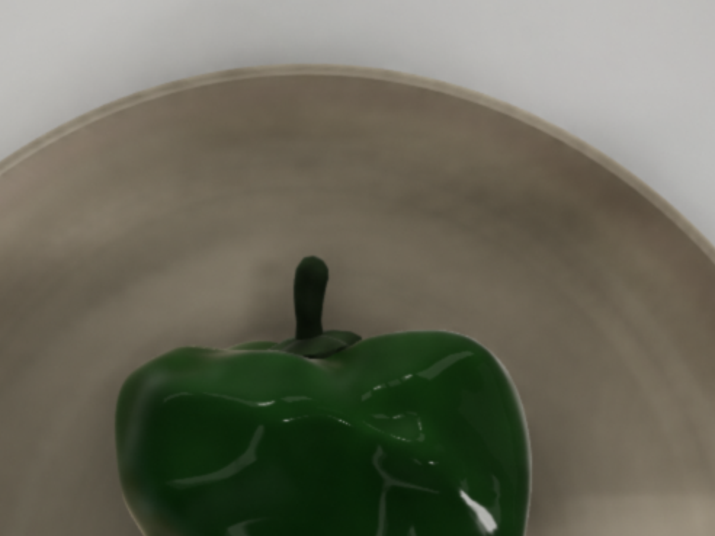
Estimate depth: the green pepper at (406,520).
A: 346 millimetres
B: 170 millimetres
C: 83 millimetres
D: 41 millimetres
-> C
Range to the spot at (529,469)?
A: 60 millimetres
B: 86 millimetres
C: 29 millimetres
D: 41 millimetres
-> B
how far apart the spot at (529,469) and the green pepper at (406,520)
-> 19 millimetres
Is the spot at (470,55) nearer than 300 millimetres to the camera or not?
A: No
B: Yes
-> B
